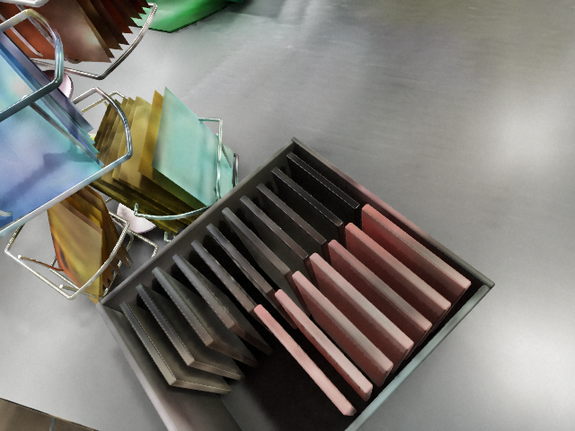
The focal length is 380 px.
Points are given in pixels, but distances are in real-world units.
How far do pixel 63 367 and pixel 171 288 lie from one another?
14.7 centimetres

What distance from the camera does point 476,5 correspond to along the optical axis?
340 millimetres

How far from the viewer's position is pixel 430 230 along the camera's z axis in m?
0.252

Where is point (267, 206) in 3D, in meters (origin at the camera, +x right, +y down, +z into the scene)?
(-0.011, -0.005, 0.208)

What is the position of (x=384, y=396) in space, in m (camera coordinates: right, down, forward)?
(0.034, 0.065, 0.137)

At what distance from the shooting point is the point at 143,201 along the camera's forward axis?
9.43 inches

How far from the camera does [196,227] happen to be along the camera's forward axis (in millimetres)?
187

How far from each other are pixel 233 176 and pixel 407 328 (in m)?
0.187

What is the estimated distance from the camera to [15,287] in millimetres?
290

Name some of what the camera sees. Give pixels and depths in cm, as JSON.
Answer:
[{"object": "yellow-orange tea sachets", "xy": [75, 262], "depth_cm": 25.0}, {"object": "dark tea sachets", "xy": [182, 337], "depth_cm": 16.8}, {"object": "pink tea sachets", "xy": [378, 280], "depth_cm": 15.5}, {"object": "wire rack", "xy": [57, 74], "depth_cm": 12.2}, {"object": "olive tea bags", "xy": [147, 206], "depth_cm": 24.7}]

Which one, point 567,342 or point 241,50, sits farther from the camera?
point 241,50

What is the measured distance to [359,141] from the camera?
29.5cm

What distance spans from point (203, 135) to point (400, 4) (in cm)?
23.5

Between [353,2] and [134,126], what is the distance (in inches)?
10.25

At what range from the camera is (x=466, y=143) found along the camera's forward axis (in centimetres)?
27.8

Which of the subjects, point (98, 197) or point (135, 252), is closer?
point (98, 197)

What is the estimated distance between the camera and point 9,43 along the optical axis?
146 mm

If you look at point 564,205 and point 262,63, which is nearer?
point 564,205
